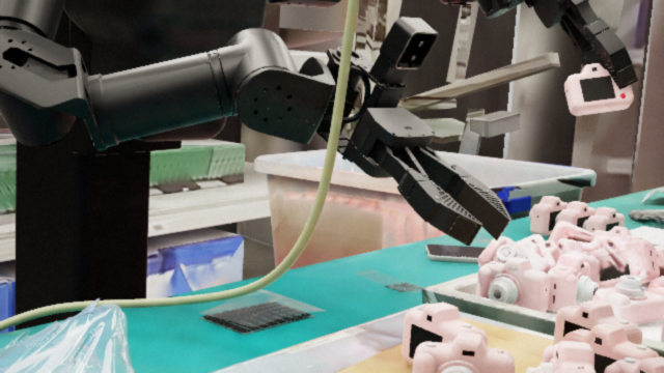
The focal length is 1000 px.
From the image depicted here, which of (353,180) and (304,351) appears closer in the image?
(304,351)

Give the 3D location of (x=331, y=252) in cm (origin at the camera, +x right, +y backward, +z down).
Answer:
(-0.1, -208.5, 13.7)

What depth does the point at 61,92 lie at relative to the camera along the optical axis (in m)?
1.019

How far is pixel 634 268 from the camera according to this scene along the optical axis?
1235 mm

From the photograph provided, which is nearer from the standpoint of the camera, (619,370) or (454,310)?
(619,370)

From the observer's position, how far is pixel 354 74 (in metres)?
1.116

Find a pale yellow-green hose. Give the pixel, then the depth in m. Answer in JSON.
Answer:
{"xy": [336, 132], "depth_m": 0.883}

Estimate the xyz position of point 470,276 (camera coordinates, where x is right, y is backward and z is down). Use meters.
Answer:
(0.175, -1.259, 0.113)

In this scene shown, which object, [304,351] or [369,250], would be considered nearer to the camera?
[304,351]

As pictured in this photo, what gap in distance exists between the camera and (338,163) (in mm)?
2403

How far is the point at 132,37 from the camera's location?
4.578 feet

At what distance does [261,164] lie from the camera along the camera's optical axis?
214.9 centimetres

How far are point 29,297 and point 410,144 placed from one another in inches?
34.56

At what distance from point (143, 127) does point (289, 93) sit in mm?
165

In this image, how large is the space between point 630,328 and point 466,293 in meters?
0.288

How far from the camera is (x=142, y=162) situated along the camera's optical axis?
5.407 ft

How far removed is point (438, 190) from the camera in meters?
1.008

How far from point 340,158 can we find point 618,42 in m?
1.176
